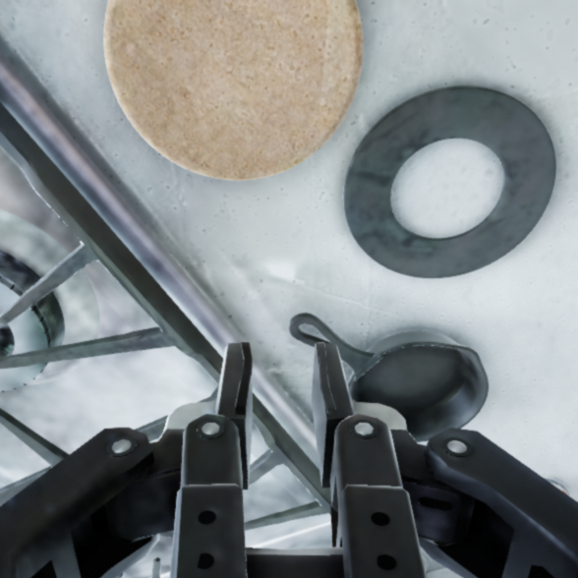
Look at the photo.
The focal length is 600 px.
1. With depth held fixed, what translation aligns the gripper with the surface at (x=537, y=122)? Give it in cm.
13.5 centimetres to the right; 4.4 centimetres up.
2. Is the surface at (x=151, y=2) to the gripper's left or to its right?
Left.
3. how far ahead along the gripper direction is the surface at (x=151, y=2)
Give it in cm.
14.0 centimetres.
